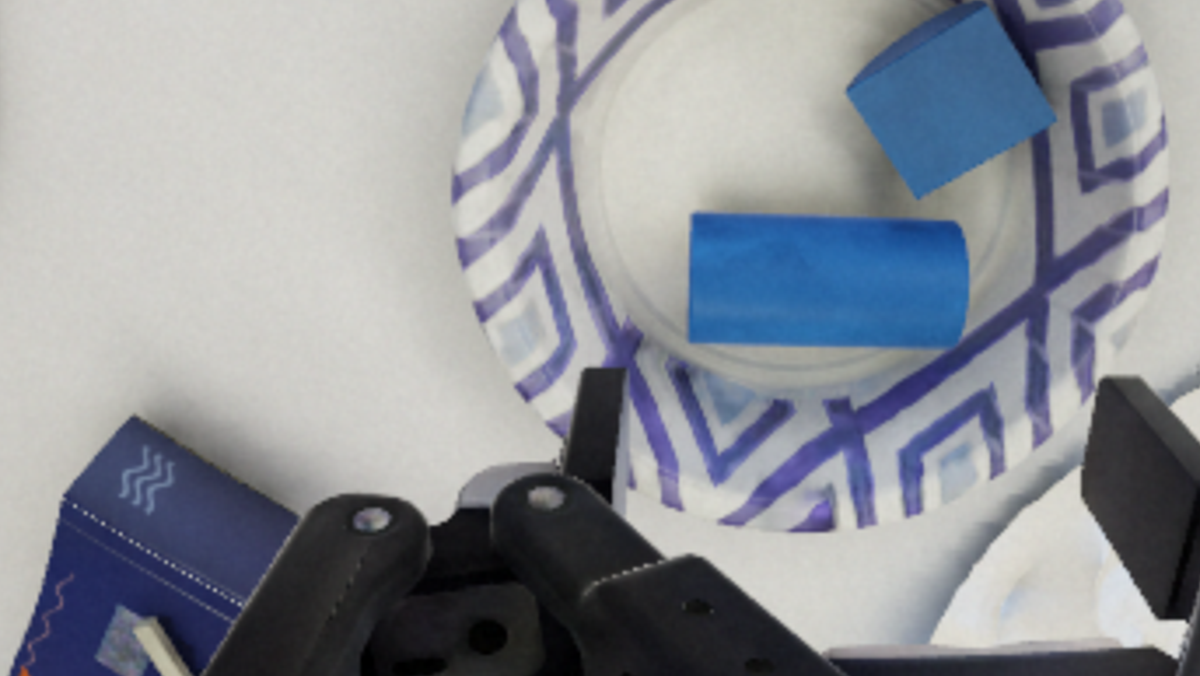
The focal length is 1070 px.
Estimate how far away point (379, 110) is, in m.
0.24
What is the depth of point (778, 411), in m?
0.25
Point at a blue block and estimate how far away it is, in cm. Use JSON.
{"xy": [918, 264], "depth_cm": 22.4}
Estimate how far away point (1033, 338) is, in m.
0.23
